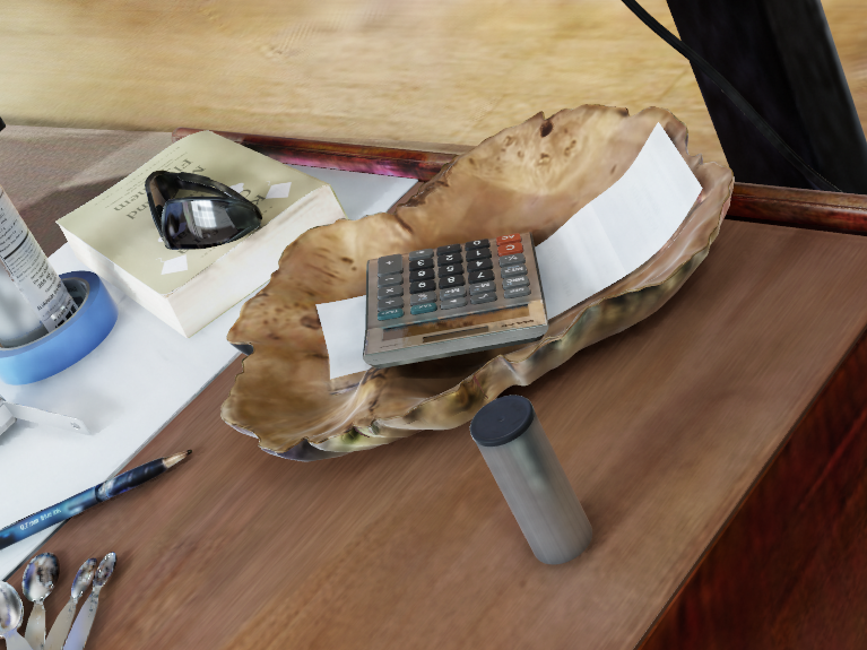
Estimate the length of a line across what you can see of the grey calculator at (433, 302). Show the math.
Real size: about 10.1 cm
Edges: (365, 315), (541, 284)
Size in the image = sqrt((541 - 365)^2 + (315 - 284)^2) = 179 px
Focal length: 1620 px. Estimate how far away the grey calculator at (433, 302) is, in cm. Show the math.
Depth = focal length * real size / size in the image = 1620 * 10.1 / 179 = 91.4 cm
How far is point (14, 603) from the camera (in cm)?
89.8
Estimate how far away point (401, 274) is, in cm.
95.3
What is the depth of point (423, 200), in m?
1.009
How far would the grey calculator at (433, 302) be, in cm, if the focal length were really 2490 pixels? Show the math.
Depth = focal length * real size / size in the image = 2490 * 10.1 / 179 = 140.5 cm
